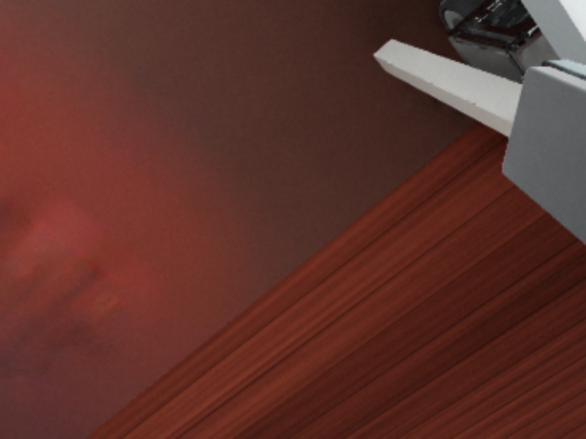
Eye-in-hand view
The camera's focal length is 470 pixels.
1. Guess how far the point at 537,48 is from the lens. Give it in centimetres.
It's 55.1 centimetres away.
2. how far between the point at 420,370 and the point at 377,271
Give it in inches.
Best guess: 13.5 inches.
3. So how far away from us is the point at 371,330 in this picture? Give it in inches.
I'd estimate 49.9 inches.
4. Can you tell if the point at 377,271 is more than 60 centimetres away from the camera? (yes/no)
yes
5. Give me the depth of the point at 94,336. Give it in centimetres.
The depth is 113.5 centimetres.
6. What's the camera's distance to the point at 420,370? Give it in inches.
53.5 inches or so.
